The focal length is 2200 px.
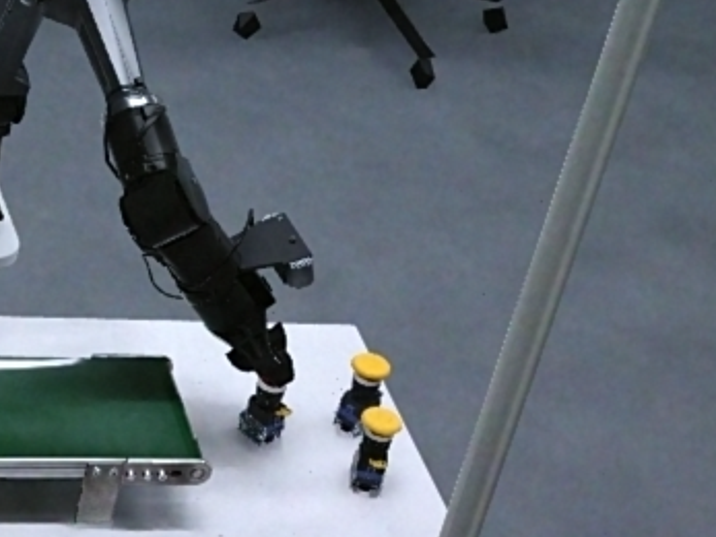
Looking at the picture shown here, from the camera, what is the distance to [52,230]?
366.2 centimetres

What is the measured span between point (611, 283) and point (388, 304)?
1.509 feet

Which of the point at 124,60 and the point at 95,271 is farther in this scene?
the point at 95,271

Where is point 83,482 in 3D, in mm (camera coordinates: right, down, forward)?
(-233, 182, 1864)

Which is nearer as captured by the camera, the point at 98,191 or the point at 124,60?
the point at 124,60

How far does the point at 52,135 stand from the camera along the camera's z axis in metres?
3.92

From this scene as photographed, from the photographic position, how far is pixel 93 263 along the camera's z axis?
11.837 feet

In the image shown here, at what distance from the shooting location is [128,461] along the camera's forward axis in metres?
1.86

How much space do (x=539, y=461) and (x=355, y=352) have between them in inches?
50.21

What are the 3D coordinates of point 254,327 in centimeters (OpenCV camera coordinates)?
(-9.1, 5.2, 193.4)

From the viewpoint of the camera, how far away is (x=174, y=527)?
6.284 ft

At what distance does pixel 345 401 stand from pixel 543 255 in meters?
1.30

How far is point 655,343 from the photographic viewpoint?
381.0 cm

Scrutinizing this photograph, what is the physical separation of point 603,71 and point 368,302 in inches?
116.37

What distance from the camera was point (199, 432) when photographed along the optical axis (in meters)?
2.04

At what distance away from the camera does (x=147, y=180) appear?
1850mm
